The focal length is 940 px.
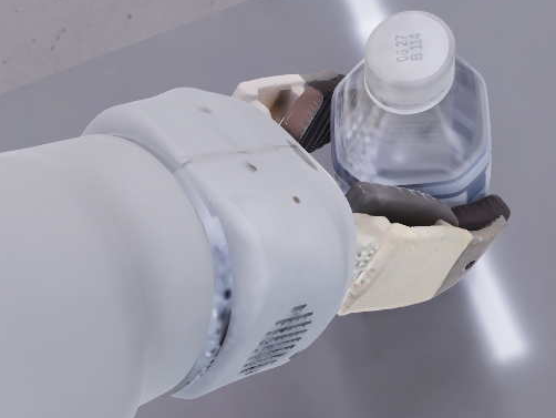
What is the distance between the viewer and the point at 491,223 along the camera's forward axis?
14.29 inches

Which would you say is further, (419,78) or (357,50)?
(357,50)

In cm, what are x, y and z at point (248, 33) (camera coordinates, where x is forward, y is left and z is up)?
(54.9, 1.7, 10.3)

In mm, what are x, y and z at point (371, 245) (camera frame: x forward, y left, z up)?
(313, -31, -12)

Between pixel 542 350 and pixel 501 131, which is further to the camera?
pixel 501 131

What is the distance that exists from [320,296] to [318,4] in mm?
310

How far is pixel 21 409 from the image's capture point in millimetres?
181

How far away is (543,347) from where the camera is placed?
18.13 inches

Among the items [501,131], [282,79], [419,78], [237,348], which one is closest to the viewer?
[237,348]

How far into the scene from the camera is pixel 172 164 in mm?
256

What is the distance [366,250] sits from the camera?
313mm

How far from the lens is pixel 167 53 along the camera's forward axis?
1.811 feet

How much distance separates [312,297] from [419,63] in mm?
86

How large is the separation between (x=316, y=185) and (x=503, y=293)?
220 mm

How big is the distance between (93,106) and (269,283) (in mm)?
319

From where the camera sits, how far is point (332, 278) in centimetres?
27.6

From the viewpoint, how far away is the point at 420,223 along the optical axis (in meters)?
0.338

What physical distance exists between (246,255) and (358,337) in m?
0.233

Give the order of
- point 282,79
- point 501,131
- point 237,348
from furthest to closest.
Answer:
point 501,131 → point 282,79 → point 237,348

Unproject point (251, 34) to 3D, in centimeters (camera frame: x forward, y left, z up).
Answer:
(54.8, 1.5, 10.2)

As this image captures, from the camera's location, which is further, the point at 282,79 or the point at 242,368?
the point at 282,79

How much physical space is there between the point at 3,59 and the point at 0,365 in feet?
5.032

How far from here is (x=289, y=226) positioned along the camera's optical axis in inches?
10.37
